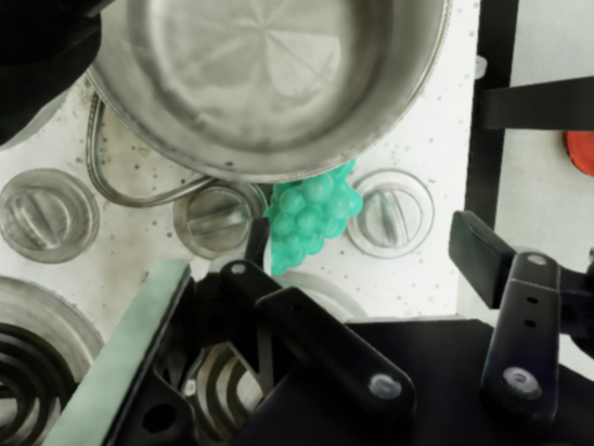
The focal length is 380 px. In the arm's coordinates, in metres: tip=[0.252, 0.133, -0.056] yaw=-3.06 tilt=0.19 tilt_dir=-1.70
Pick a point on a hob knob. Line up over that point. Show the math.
Hob knob: at (383, 215)
Where the gripper would land: (347, 210)
Offset right in the picture ≈ 0.023 m
Offset up in the picture ≈ -0.007 m
Picture right, in the arm's axes = (cos(yaw), sin(yaw)) = (cos(-3.06), sin(-3.06)) = (-0.997, -0.082)
Picture up, in the arm's axes = (-sin(yaw), cos(yaw)) = (0.082, -0.997)
Move = offset right * picture right + offset up * picture up = 0.023 * (-0.997, -0.082) + (-0.007) * (0.082, -0.997) = (-0.024, 0.005) m
Target = tip + move = (0.252, 0.133) + (-0.024, 0.005) = (0.228, 0.138) m
Distance to move = sqrt((-0.024)^2 + 0.005^2) = 0.025 m
Lined up before the move (within 0.02 m)? 0.025 >= 0.02, so no
